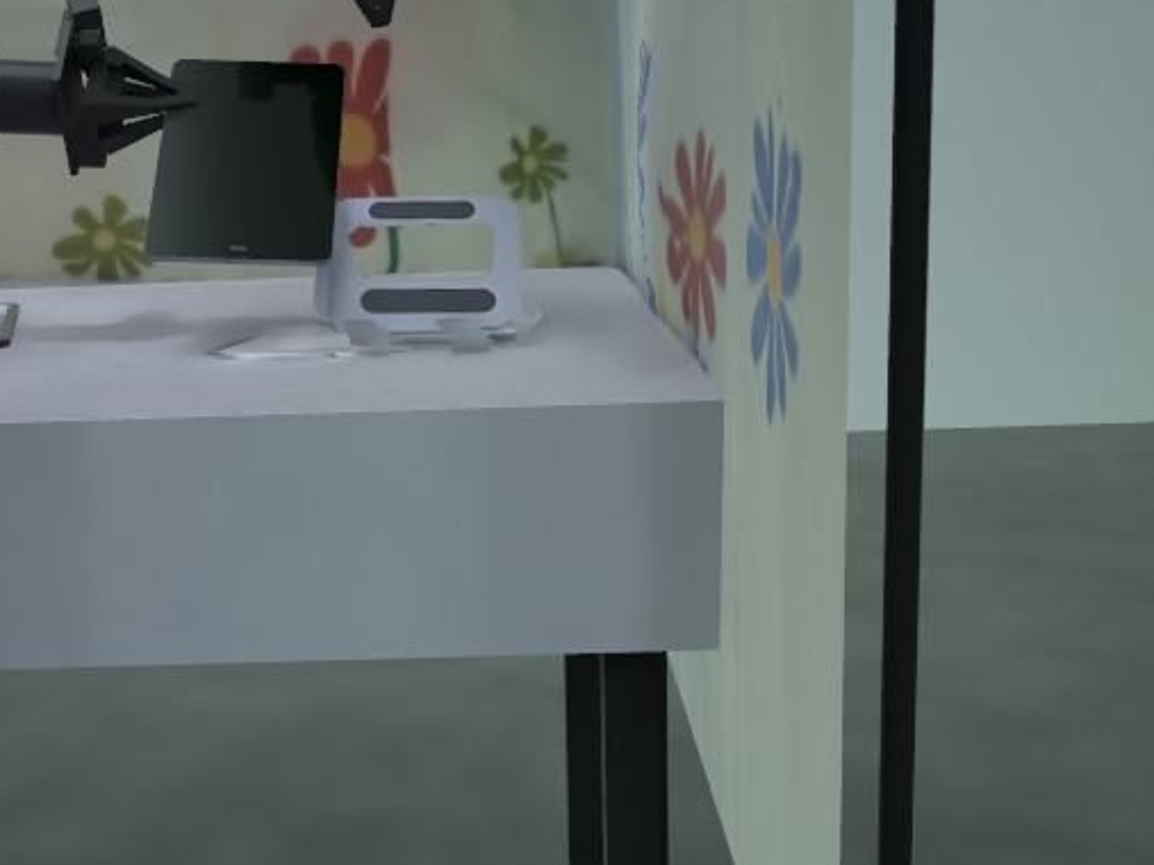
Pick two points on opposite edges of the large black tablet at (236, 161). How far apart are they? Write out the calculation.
True span: about 13.7 cm
Endpoints: (159, 156), (338, 169)
Apparent span = sqrt((338 - 159)^2 + (169 - 156)^2) = 179 px
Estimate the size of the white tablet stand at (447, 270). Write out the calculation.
True span: about 15.1 cm
Endpoints: (316, 274), (521, 269)
Apparent span = sqrt((521 - 316)^2 + (274 - 269)^2) = 205 px
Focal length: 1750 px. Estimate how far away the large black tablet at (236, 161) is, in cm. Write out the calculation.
Distance from the camera = focal length * true span / apparent span = 1750 * 13.7 / 179 = 133.9 cm
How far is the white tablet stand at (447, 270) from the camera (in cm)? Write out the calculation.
Distance from the camera = focal length * true span / apparent span = 1750 * 15.1 / 205 = 128.9 cm
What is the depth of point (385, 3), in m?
1.32
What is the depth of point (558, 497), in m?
1.07
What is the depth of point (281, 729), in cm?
250.3
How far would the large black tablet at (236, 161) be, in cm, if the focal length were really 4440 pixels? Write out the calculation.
Distance from the camera = focal length * true span / apparent span = 4440 * 13.7 / 179 = 339.8 cm
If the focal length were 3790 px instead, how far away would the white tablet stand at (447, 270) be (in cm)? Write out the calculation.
Distance from the camera = focal length * true span / apparent span = 3790 * 15.1 / 205 = 279.2 cm
